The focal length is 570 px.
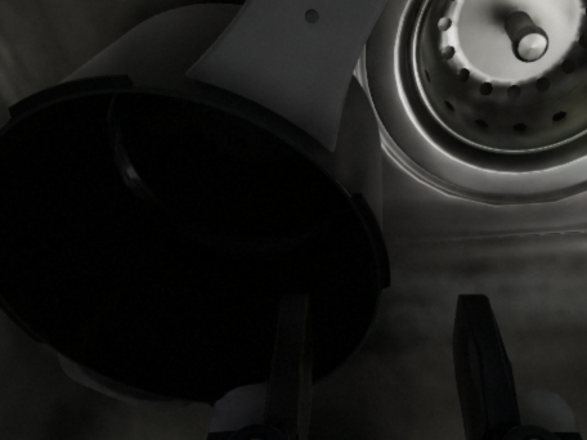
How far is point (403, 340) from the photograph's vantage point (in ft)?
0.790

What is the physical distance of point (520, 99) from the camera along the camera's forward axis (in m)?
0.225

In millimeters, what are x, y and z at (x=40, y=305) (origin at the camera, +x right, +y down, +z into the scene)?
(-78, 27, 189)

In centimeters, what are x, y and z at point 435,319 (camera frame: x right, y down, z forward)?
(6.2, 4.3, 24.1)

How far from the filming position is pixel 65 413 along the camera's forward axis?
23.8 cm

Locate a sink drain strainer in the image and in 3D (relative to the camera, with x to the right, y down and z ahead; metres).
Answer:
[523, 19], at (0.083, -0.072, 0.199)

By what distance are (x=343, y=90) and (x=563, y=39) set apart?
0.129m

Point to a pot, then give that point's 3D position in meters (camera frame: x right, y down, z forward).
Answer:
(149, 295), at (-0.053, 0.028, 0.222)

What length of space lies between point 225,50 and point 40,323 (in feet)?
0.364

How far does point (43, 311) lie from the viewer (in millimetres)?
189

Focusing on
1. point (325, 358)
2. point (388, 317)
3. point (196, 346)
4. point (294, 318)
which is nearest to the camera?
point (294, 318)

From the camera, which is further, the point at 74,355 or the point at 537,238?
the point at 537,238

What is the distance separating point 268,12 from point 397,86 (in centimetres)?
9.2

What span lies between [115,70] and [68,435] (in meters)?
0.158

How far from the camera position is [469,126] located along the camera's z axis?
21.6 centimetres

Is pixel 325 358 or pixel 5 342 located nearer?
pixel 325 358

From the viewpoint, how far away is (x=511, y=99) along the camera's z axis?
8.88 inches

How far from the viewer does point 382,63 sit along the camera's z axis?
197 mm

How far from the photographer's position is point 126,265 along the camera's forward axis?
0.731 ft
